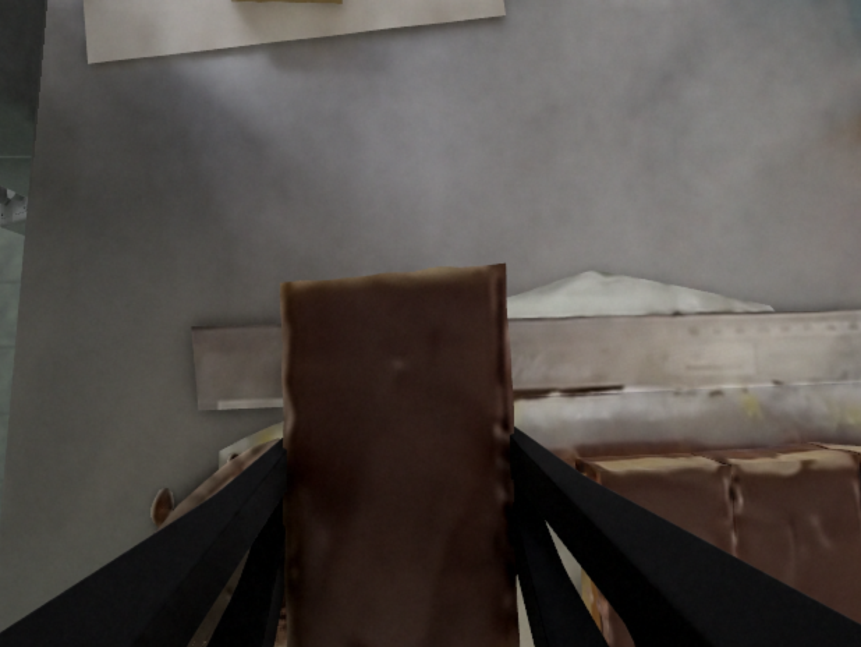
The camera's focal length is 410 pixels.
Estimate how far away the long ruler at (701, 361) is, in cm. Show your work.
Physical span ≈ 3.4 cm
Endpoints: (700, 314), (703, 388)
Span in the image = √((703 - 700)² + (388 - 314)²) = 74 px
Depth = focal length · physical span / span in the image = 410 · 3.4 / 74 = 18.8 cm
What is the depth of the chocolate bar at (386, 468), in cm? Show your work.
Physical span ≈ 5.3 cm
Endpoints: (287, 470), (509, 466)
Span in the image = √((509 - 287)² + (470 - 466)²) = 222 px
Depth = focal length · physical span / span in the image = 410 · 5.3 / 222 = 9.8 cm
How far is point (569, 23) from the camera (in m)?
0.203
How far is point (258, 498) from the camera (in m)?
0.079
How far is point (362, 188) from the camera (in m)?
0.197
